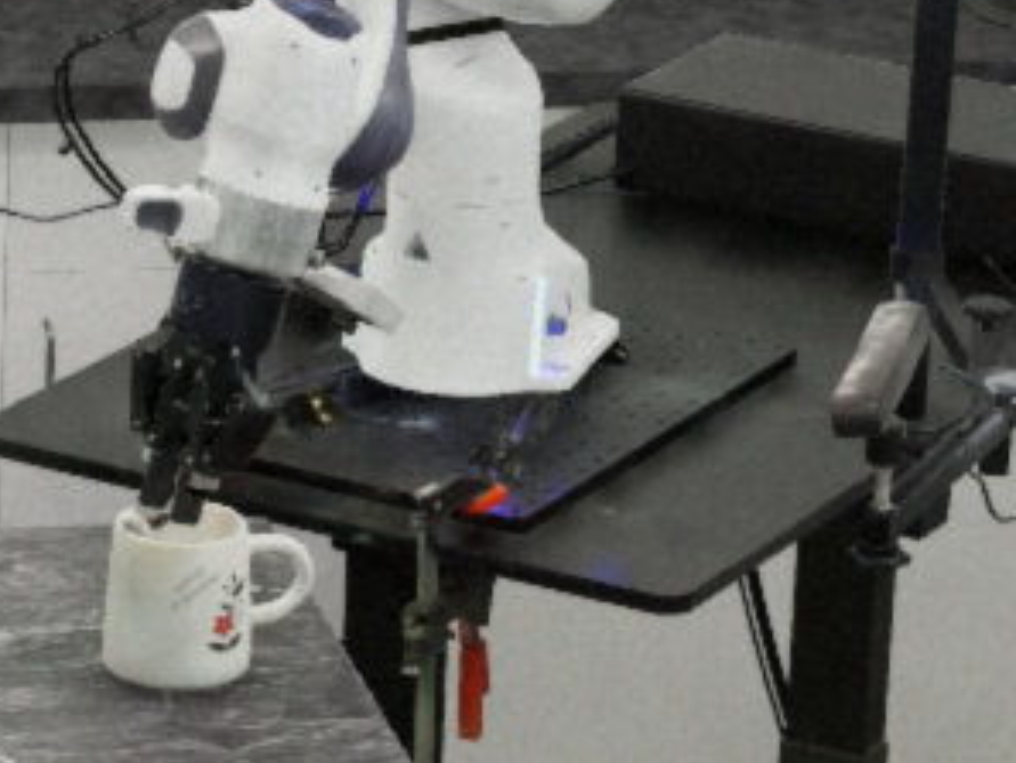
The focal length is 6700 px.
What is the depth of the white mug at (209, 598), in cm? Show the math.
Actual size ≈ 13.3 cm
Edges: (106, 589), (297, 606)
Apparent size = √((297 - 106)² + (606 - 589)²) = 192 px
Distance from the camera = focal length × actual size / apparent size = 6700 × 13.3 / 192 = 464.1 cm
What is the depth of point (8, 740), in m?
4.407
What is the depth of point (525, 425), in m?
4.898
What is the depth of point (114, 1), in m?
6.404
